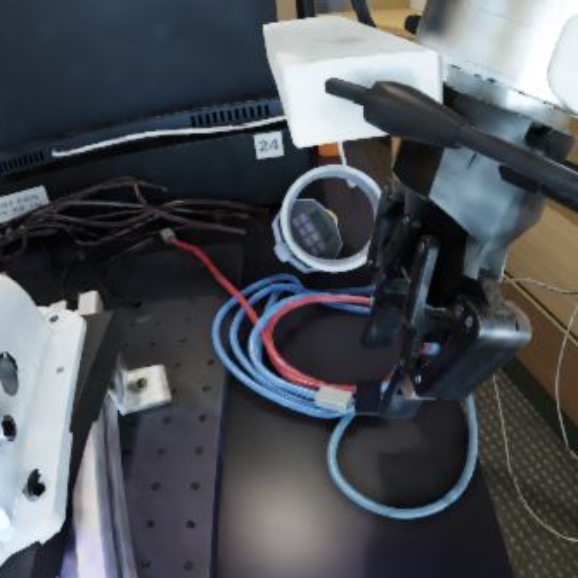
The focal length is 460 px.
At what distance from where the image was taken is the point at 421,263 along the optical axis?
20.1 centimetres

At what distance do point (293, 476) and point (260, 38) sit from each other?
40.4 cm

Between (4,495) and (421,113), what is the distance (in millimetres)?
225

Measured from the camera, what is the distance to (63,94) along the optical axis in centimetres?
45.3

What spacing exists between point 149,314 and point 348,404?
0.656ft

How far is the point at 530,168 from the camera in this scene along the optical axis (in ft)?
0.22

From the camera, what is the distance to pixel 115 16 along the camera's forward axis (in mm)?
386

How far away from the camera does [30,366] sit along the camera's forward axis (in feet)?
0.77

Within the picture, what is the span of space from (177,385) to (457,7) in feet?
0.94

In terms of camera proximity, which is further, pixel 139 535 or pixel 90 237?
pixel 90 237

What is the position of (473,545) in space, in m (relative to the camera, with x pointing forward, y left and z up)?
(0.210, -0.098, -0.140)

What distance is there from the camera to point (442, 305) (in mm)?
206

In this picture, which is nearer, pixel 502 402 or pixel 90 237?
pixel 90 237

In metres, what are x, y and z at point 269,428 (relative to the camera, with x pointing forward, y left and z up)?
(0.296, 0.014, -0.092)

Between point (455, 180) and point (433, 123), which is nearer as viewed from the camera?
point (433, 123)

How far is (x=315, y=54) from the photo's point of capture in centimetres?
10.2

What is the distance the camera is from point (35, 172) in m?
0.50

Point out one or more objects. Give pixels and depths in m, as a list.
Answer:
- white ringed gadget [300, 231]: 0.412 m
